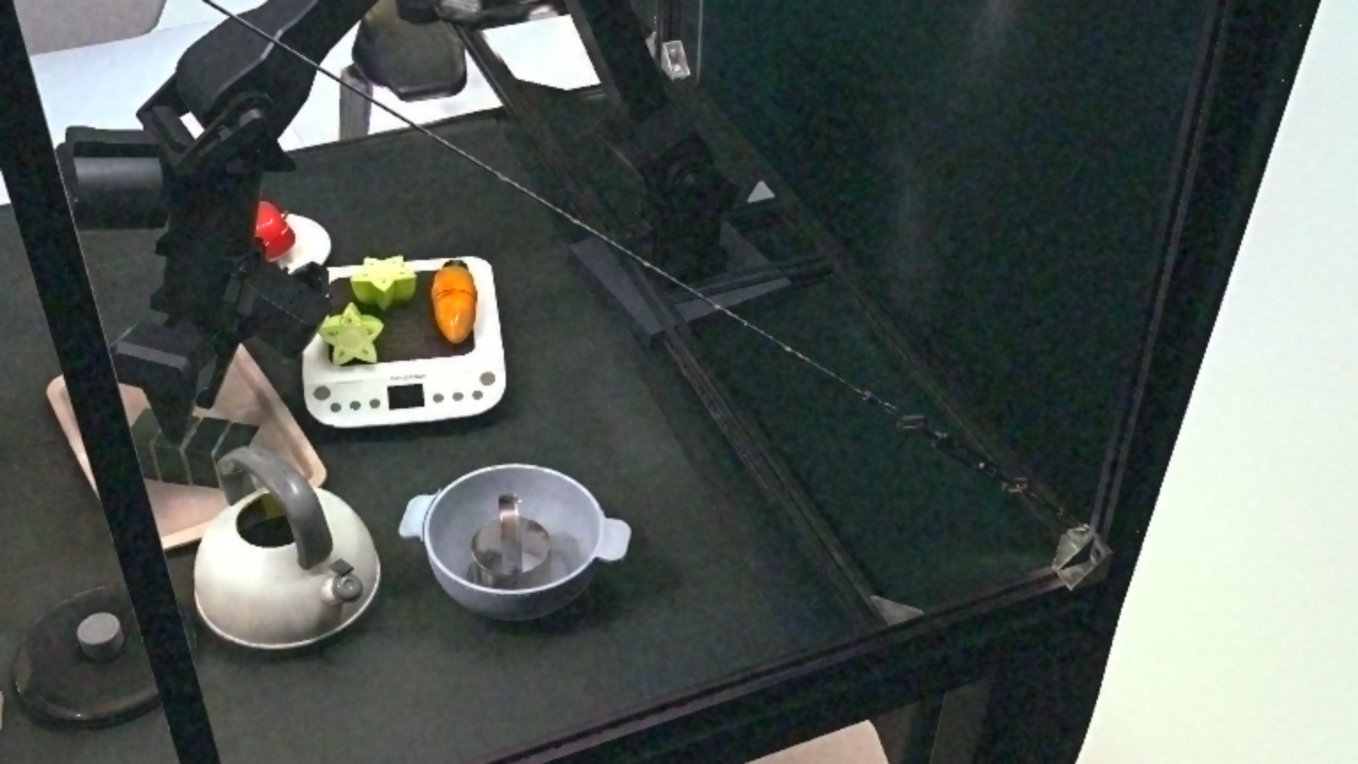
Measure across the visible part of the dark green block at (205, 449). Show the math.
Actual size ≈ 5.1 cm
Edge pixels: (199, 486), (211, 417)
Size in pixels = √((211 - 199)² + (486 - 417)²) = 70 px
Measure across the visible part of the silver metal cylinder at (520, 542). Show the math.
Actual size ≈ 5.4 cm
Edge pixels: (472, 542), (551, 542)
Size in pixels = 551 - 472 = 79 px
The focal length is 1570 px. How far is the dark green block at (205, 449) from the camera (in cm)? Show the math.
Distance from the camera = focal length · actual size / size in pixels = 1570 · 5.1 / 70 = 114.4 cm
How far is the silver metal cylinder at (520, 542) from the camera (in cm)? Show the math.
Distance from the camera = focal length · actual size / size in pixels = 1570 · 5.4 / 79 = 107.3 cm
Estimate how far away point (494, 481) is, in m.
1.099
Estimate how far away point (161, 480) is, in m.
1.142
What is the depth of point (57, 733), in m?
0.981
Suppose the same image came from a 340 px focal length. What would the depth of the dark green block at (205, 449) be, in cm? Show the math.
Distance from the camera = focal length · actual size / size in pixels = 340 · 5.1 / 70 = 24.8 cm
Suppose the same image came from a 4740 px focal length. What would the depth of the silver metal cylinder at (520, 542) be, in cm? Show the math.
Distance from the camera = focal length · actual size / size in pixels = 4740 · 5.4 / 79 = 324.0 cm
